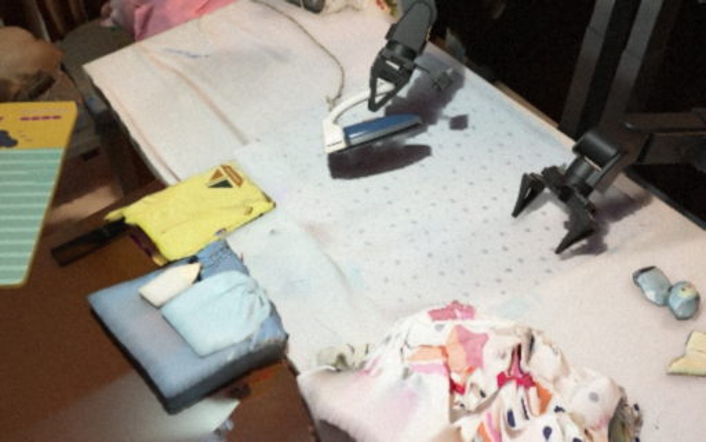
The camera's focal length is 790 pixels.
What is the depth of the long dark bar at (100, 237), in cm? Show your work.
Actual span ~ 14.2 cm
Opposite edges: (54, 259), (133, 223)
Span in pixels = sqrt((133 - 54)**2 + (259 - 223)**2) = 87 px
Depth = focal length * actual span / span in pixels = 790 * 14.2 / 87 = 128.9 cm
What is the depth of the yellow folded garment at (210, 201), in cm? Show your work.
Actual span ~ 20.8 cm
Opposite edges: (149, 236), (250, 179)
Span in pixels = sqrt((250 - 149)**2 + (236 - 179)**2) = 116 px
Depth = focal length * actual span / span in pixels = 790 * 20.8 / 116 = 141.7 cm
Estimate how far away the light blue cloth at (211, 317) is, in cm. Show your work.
Actual span ~ 14.0 cm
Opposite edges: (183, 338), (259, 283)
Span in pixels = sqrt((259 - 183)**2 + (338 - 283)**2) = 94 px
Depth = focal length * actual span / span in pixels = 790 * 14.0 / 94 = 117.7 cm
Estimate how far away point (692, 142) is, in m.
1.333
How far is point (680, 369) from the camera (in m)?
1.180
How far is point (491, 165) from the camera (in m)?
1.482
